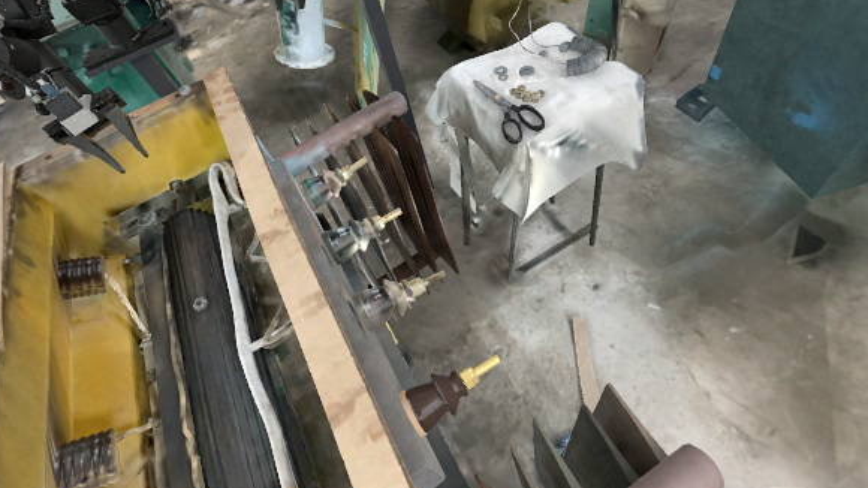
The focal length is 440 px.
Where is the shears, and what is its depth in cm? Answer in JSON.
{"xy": [503, 101], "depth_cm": 97.7}
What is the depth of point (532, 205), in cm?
104.0
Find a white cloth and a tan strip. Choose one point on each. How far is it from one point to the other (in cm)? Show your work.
White cloth: pixel (576, 145), depth: about 98.6 cm
Tan strip: pixel (585, 364), depth: about 131.4 cm
Offset across the image: about 62.0 cm
Depth offset = 131.4 - 98.6 = 32.8 cm
Distance = sqrt(offset across the image^2 + depth offset^2) = sqrt(62.0^2 + 32.8^2) = 70.1 cm
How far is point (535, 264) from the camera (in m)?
1.48
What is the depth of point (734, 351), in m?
1.28
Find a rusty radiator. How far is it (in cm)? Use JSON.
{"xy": [383, 114], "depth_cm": 90.5}
